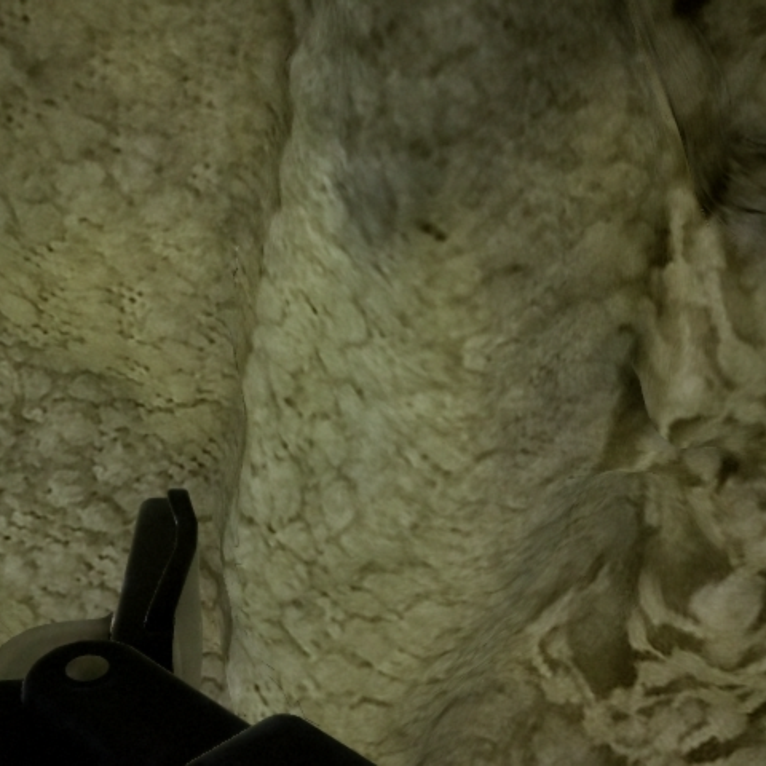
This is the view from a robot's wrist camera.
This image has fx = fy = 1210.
what sideways move puts the gripper in line with pixel (29, 329)?
[a] left 0.09 m
[b] right 0.09 m
a

what sideways move puts the gripper in line with pixel (706, 742)?
[a] left 0.07 m
[b] right 0.07 m
b

Would the hand remain short of pixel (29, 329) following a 0.2 m forward move along its axis?
[a] Yes
[b] No
b

Along the approach vector, what's the offset from the TCP to pixel (706, 742)?
[a] 0.02 m
[b] 0.04 m
[c] 0.08 m
c

